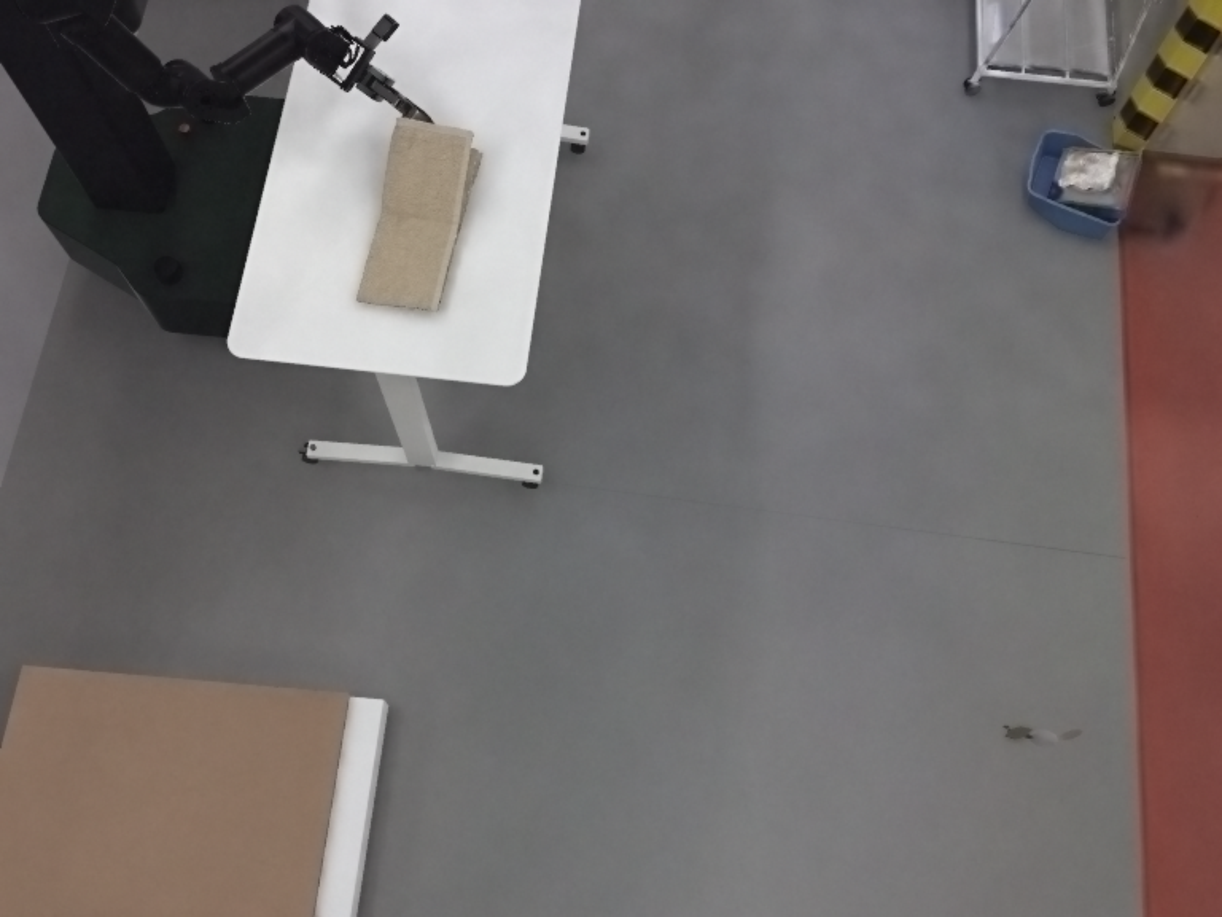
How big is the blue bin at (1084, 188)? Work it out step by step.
Actual size ≈ 29.1 cm
Edges: (1029, 170), (1132, 200)
Apparent size = √((1132 - 1029)² + (200 - 170)²) = 107 px
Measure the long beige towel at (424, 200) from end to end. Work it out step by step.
Actual size ≈ 38.4 cm
Edges: (402, 305), (441, 125)
Apparent size = √((441 - 402)² + (305 - 125)²) = 184 px
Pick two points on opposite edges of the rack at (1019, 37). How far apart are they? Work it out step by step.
Actual size ≈ 42.2 cm
Edges: (975, 42), (1129, 53)
Apparent size = √((1129 - 975)² + (53 - 42)²) = 154 px
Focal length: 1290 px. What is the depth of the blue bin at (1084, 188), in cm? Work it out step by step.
Depth = focal length · actual size / apparent size = 1290 · 29.1 / 107 = 350.8 cm
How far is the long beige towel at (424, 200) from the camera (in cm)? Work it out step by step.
Depth = focal length · actual size / apparent size = 1290 · 38.4 / 184 = 269.2 cm
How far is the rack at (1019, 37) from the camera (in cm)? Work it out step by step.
Depth = focal length · actual size / apparent size = 1290 · 42.2 / 154 = 353.5 cm
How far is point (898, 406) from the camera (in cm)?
342.0
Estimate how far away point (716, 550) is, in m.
3.27
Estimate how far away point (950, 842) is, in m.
3.02
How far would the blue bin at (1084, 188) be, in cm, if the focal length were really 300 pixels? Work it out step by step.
Depth = focal length · actual size / apparent size = 300 · 29.1 / 107 = 81.6 cm
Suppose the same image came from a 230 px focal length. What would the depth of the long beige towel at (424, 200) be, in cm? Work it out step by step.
Depth = focal length · actual size / apparent size = 230 · 38.4 / 184 = 48.0 cm
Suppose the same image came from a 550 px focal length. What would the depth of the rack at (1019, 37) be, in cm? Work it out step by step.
Depth = focal length · actual size / apparent size = 550 · 42.2 / 154 = 150.7 cm
